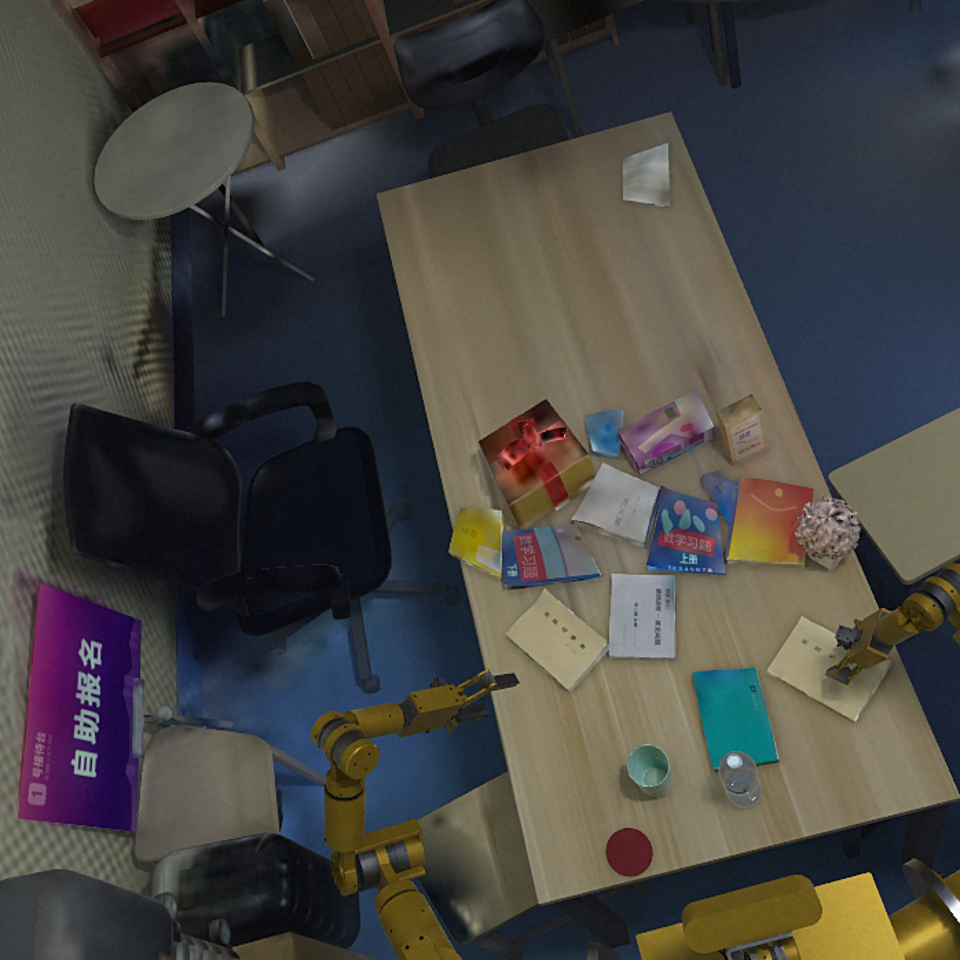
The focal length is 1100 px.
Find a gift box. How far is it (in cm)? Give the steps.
Pixel: (539, 483)
Endpoints: (509, 421), (563, 505)
Apparent size = sqrt((563 - 509)^2 + (505 - 421)^2) = 100 px
Actual size ≈ 23.3 cm
Distance = focal length * actual size / apparent size = 1100 * 23.3 / 100 = 256.3 cm
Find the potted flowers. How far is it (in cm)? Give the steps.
Pixel: (827, 526)
Endpoints: (804, 549), (851, 509)
Apparent size = sqrt((851 - 804)^2 + (549 - 509)^2) = 62 px
Actual size ≈ 12.0 cm
Distance = focal length * actual size / apparent size = 1100 * 12.0 / 62 = 212.9 cm
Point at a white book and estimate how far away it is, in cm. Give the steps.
Pixel: (603, 506)
Endpoints: (587, 493), (653, 521)
Apparent size = sqrt((653 - 587)^2 + (521 - 493)^2) = 72 px
Actual size ≈ 16.6 cm
Distance = focal length * actual size / apparent size = 1100 * 16.6 / 72 = 253.6 cm
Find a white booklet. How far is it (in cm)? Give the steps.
Pixel: (652, 604)
Endpoints: (642, 574), (642, 659)
Apparent size = 659 - 574 = 85 px
Actual size ≈ 19.0 cm
Distance = focal length * actual size / apparent size = 1100 * 19.0 / 85 = 245.9 cm
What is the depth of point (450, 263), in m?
3.015
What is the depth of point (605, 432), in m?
2.571
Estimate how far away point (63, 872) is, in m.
1.927
